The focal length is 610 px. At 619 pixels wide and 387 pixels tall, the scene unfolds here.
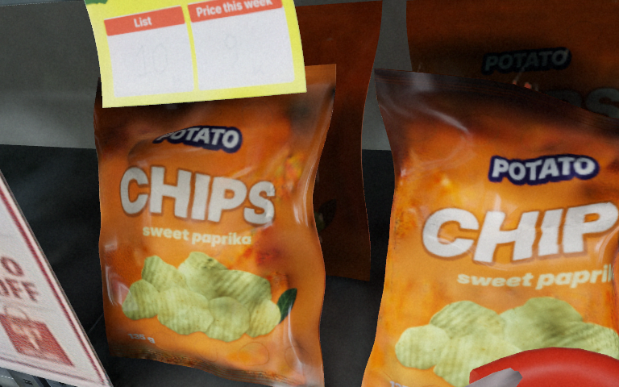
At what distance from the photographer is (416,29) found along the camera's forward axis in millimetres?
559

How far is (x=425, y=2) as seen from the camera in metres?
0.559

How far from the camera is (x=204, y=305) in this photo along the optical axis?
0.487m

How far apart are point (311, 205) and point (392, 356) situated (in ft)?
0.403

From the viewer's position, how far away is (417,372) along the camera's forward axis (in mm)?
421

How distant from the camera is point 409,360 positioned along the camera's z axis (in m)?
0.423

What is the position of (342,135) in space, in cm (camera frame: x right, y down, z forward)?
(2.9, -5.1, 54.3)

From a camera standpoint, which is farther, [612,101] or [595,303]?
[612,101]

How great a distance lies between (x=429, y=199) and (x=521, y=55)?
18.4cm

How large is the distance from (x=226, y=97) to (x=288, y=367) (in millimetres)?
301

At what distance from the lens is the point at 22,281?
0.440 metres

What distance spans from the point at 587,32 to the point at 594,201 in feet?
0.635

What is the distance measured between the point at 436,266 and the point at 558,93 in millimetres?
196

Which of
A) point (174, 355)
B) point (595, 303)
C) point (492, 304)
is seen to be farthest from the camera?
point (174, 355)

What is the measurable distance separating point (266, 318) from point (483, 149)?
0.219m

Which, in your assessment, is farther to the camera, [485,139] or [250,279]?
[250,279]

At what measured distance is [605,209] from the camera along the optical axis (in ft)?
1.194

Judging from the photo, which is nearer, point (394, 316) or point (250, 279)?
point (394, 316)

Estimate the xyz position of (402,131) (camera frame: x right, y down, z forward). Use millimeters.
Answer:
(65, -44, 425)

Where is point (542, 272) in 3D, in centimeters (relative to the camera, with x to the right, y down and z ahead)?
(14.0, 4.7, 36.5)

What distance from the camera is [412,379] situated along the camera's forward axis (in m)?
0.424

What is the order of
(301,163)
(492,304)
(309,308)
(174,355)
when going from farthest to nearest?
(174,355)
(309,308)
(301,163)
(492,304)

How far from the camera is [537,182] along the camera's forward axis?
0.394 meters
